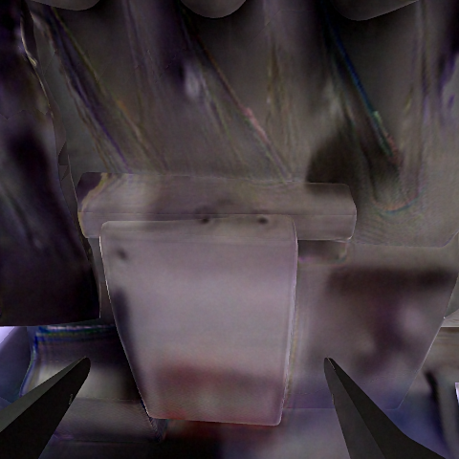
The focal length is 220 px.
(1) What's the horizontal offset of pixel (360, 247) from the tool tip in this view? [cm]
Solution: Around 6.6 cm right.
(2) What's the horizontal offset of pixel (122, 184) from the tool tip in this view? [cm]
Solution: Around 3.0 cm left.
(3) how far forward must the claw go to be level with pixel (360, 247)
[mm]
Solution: Around 24 mm forward.
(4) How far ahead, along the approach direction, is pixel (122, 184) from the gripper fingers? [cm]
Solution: Still 1.1 cm.
